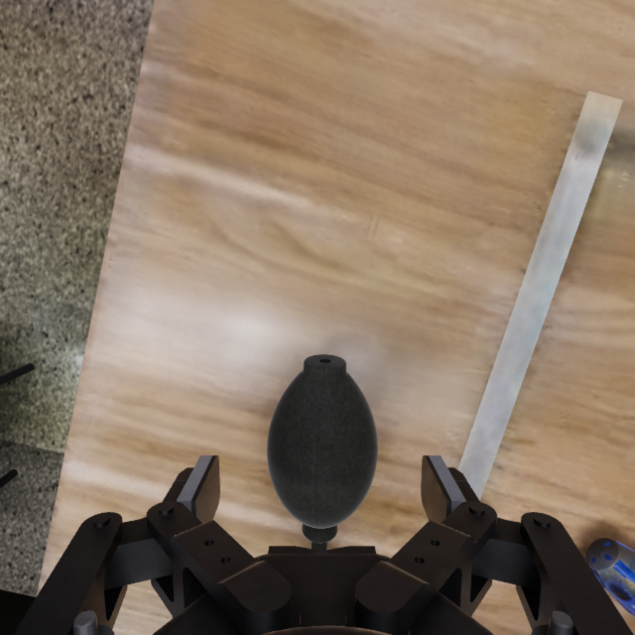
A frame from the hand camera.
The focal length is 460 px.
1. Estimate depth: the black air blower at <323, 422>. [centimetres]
The depth is 19.9 centimetres.
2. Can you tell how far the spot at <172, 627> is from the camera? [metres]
Roughly 0.106 metres.
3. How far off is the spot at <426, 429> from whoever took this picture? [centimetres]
25.4 centimetres, roughly.
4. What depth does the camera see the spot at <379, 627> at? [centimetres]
10.0 centimetres, roughly.
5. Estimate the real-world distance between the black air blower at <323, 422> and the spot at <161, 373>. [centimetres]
I'd say 10.0 centimetres.
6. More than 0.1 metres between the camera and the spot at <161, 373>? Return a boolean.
True
